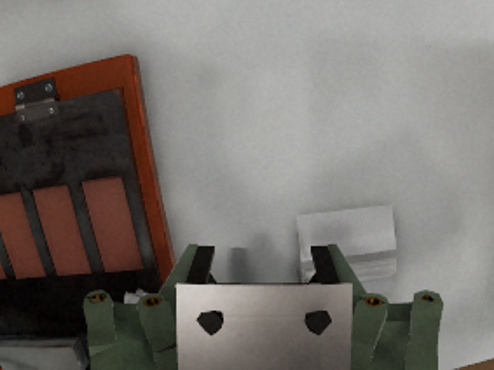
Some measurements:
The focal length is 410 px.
Along the hand's up/down axis, how far is the rectangular board at (34, 152) from the gripper's pointing line? -> 34 mm up.
How far does the hand have to reach forward to get level with the rectangular board at (34, 152)? -> About 106 mm.
How far apart sideways are the gripper tips and the rectangular board at (34, 152), and in what direction? -> 173 mm to the left.
sideways and vertical correction to aim the gripper at the point at (397, 86)? -> 98 mm to the right / 78 mm up.
